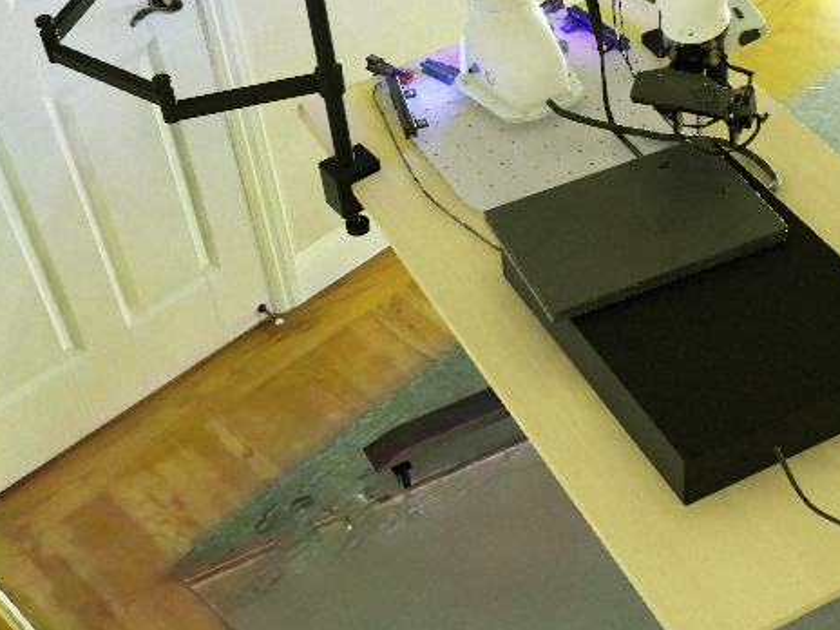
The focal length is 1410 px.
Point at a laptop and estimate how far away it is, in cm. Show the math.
Position in the image: (668, 214)
Opposite edges: (516, 268), (747, 184)
Size in the image = √((747 − 516)² + (268 − 184)²) = 246 px
Actual size ≈ 34.3 cm
Depth = focal length × actual size ÷ size in the image = 1410 × 34.3 ÷ 246 = 196.6 cm
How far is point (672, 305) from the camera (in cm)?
179.7
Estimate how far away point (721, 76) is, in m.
1.869
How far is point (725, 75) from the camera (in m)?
1.874
